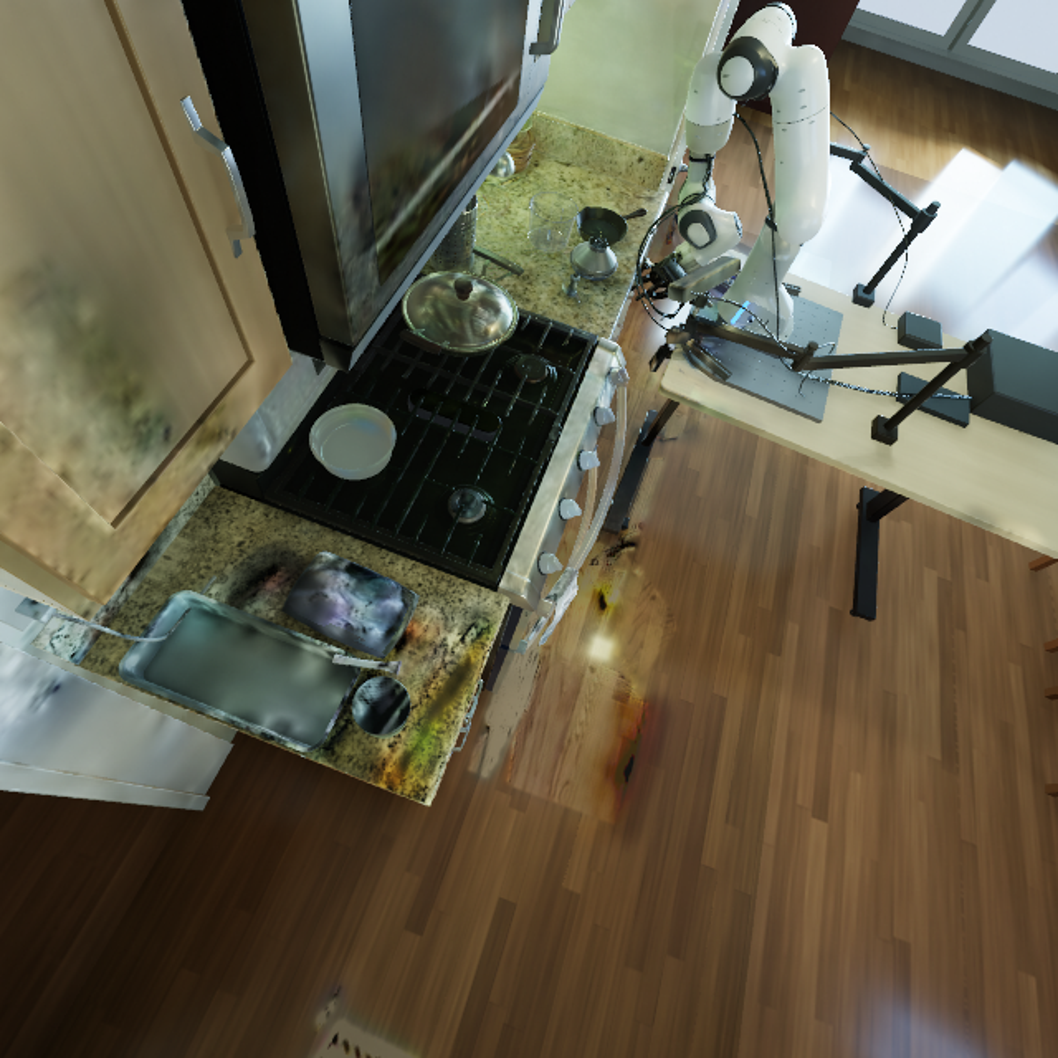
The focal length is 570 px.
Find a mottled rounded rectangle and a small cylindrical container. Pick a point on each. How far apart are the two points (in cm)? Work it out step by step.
Mottled rounded rectangle: pixel (381, 620), depth ≈ 106.3 cm
Small cylindrical container: pixel (372, 714), depth ≈ 90.7 cm
Difference in the image plane ≈ 12.7 cm
Depth difference = 106.3 − 90.7 = 15.6 cm
Total distance = √(difference in the image plane² + depth difference²) = √(12.7² + 15.6²) = 20.1 cm
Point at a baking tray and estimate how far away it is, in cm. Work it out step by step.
Location: (257, 685)
Edge pixels: (239, 727), (274, 623)
Apparent span = √((274 − 239)² + (727 − 623)²) = 110 px
Real span ≈ 17.6 cm
Distance = focal length × real span ÷ apparent span = 570 × 17.6 ÷ 110 = 91.2 cm
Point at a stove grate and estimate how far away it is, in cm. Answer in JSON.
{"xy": [402, 543], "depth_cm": 113.7}
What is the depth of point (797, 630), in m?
2.220
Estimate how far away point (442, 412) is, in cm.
133.1
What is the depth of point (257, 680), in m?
1.003
